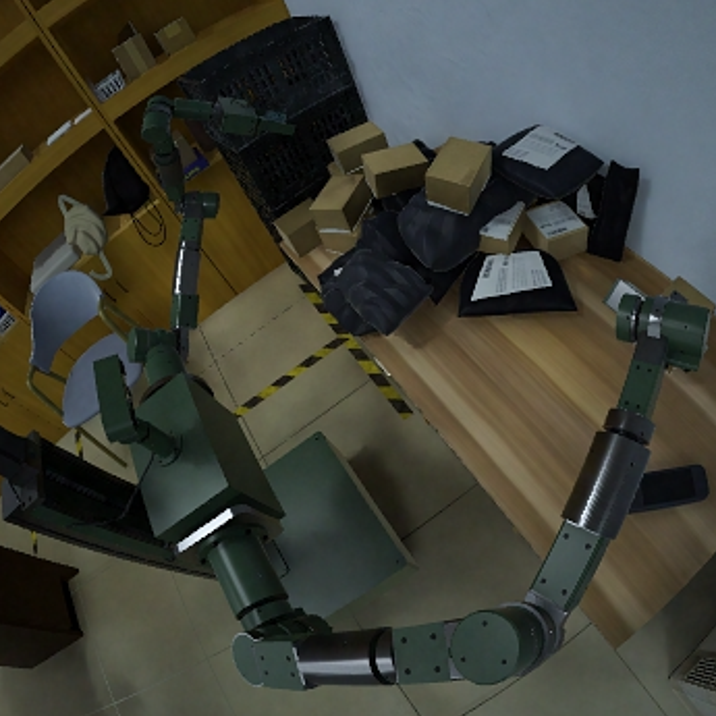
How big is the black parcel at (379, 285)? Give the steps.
Actual span ≈ 12.7 cm
Edge pixels: (357, 313), (399, 263)
Span in the image = √((399 - 357)² + (313 - 263)²) = 65 px
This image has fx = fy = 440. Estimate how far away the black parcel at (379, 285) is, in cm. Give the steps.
Depth = focal length · actual span / span in the image = 440 · 12.7 / 65 = 86.0 cm
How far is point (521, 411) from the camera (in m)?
0.71
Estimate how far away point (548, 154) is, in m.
0.72
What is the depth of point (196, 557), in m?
0.64
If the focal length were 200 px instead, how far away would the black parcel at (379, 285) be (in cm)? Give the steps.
Depth = focal length · actual span / span in the image = 200 · 12.7 / 65 = 39.1 cm
